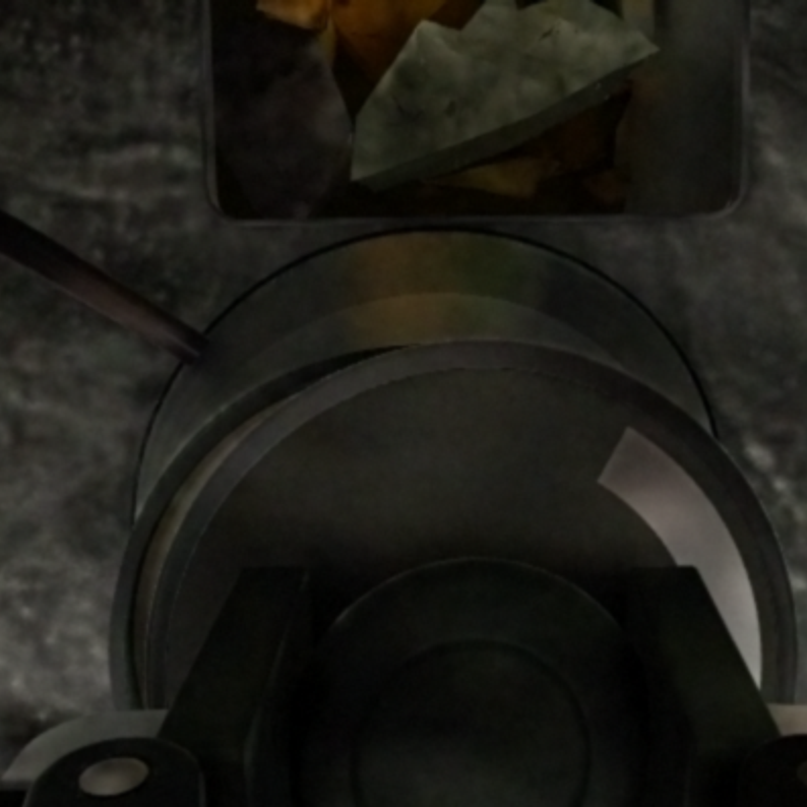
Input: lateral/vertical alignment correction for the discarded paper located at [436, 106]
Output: I'd say 10 mm to the left and 67 mm up.
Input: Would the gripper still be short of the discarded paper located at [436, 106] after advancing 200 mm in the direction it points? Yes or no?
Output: yes
